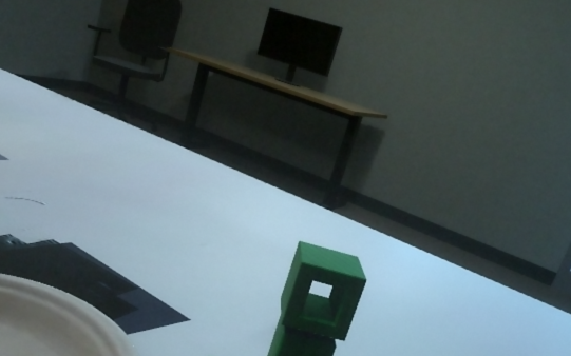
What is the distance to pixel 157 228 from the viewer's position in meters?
0.573

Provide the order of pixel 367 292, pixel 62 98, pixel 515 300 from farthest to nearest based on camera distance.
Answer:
pixel 62 98 → pixel 515 300 → pixel 367 292

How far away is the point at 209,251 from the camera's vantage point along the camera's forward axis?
553mm

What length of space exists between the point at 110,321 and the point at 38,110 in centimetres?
68.9

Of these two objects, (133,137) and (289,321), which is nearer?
(289,321)

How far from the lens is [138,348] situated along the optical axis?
36.0cm

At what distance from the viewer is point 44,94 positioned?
1.059 meters

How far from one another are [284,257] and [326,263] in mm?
443

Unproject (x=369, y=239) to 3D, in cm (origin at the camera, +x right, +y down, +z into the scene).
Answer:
(11.9, 8.7, 75.8)

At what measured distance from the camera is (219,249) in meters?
0.566

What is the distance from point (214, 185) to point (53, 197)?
0.858 ft

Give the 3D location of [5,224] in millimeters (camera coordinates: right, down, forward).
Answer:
(-247, 42, 478)

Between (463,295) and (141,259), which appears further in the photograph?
(463,295)

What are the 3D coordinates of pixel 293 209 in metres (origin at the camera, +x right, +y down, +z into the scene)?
(0.013, 0.046, 0.795)

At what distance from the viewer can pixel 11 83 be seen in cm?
106.1

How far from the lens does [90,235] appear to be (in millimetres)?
507

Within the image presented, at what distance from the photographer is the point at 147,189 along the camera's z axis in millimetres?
687

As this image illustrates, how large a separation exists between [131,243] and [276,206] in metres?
0.295

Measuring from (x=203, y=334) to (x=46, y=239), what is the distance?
17.7 centimetres

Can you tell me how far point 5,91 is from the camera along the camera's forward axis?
98.6cm

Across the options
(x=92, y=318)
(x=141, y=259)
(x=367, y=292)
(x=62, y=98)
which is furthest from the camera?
(x=62, y=98)

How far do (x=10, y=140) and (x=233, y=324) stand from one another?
1.515ft
